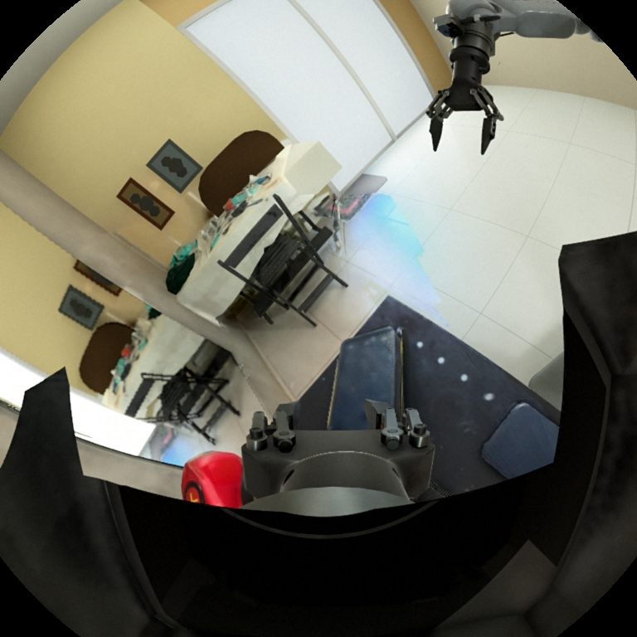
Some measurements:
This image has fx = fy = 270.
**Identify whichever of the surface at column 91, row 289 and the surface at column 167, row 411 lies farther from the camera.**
the surface at column 91, row 289

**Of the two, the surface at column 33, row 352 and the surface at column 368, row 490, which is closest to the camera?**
the surface at column 368, row 490

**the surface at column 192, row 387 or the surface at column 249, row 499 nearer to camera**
the surface at column 249, row 499

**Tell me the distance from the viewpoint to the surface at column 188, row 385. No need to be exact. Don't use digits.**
ninety-five centimetres

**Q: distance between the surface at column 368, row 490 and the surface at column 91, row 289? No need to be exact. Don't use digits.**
one hundred twenty-nine centimetres

